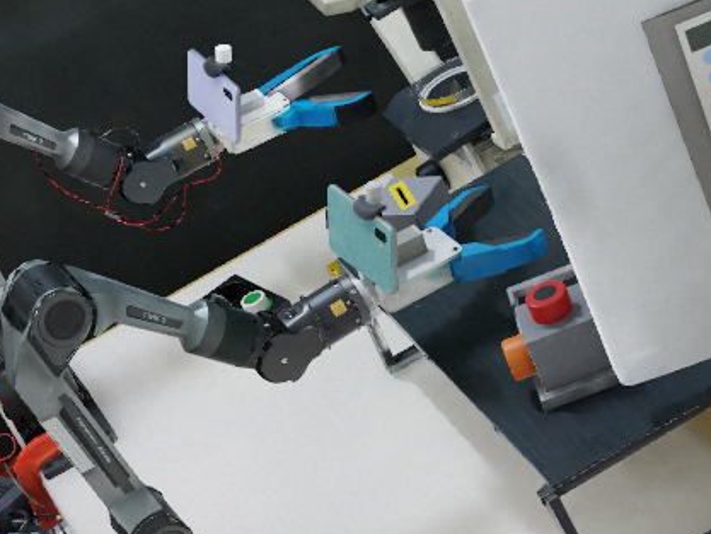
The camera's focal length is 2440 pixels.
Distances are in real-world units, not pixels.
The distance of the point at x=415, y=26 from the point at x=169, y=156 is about 0.3 m.
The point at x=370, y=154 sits 3.4 m from the camera.
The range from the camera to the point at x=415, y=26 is 2.9 m.
